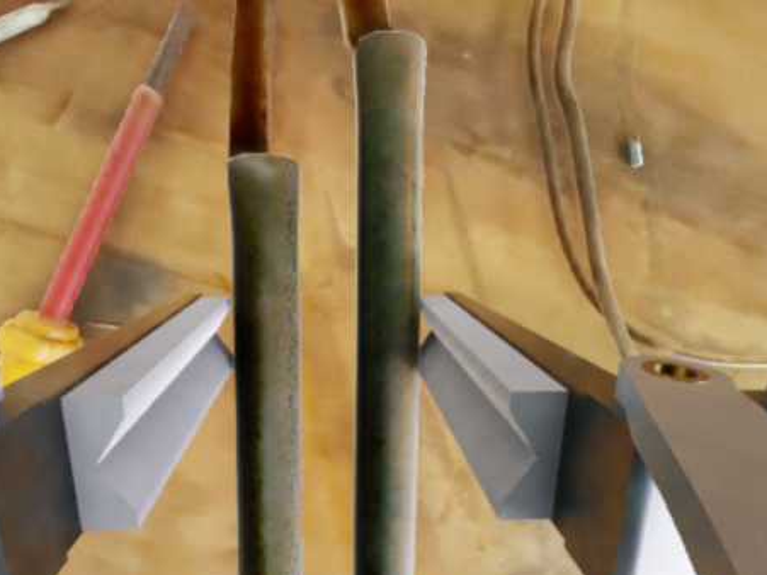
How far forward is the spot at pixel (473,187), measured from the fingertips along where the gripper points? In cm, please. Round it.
5

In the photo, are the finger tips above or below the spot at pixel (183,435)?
above

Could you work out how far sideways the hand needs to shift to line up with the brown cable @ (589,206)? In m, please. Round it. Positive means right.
+0.08

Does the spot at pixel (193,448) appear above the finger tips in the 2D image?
no

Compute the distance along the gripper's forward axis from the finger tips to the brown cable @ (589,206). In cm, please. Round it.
1

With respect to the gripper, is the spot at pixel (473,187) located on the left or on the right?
right

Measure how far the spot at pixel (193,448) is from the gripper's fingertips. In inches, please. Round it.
3

